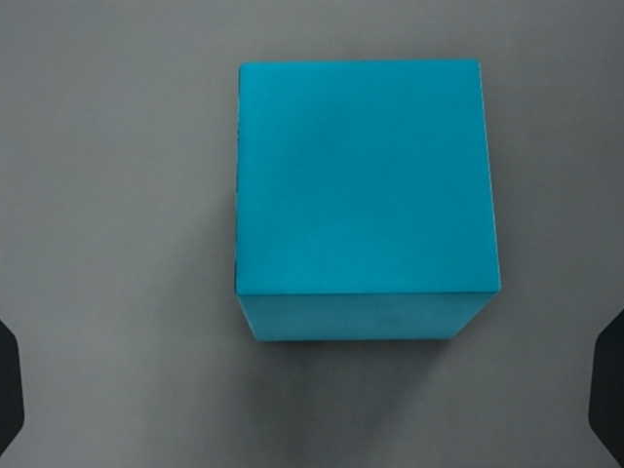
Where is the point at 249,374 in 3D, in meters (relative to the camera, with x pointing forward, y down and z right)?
(0.145, 0.028, -0.012)

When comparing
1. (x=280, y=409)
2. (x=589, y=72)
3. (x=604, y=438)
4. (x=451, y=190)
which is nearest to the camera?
(x=604, y=438)

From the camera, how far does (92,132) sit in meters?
0.162

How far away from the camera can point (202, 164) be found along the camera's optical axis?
15.9cm

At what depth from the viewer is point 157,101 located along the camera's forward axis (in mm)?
164

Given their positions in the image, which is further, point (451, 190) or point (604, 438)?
point (451, 190)

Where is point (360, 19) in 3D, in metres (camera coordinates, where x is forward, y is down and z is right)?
(0.170, -0.050, 0.011)

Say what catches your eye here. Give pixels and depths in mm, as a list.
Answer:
- blue cube (396, 209): 113 mm

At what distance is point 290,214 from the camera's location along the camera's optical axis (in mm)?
113

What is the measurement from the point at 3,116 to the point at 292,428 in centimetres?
9.3

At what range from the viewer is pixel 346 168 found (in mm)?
115

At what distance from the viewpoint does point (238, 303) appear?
15.0 centimetres

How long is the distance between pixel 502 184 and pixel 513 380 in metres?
0.041

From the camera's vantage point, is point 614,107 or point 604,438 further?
point 614,107

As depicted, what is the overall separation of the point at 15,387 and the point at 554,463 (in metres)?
0.100

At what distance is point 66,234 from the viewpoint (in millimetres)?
154

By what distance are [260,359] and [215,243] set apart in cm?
2.6

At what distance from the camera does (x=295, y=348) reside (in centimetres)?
14.7
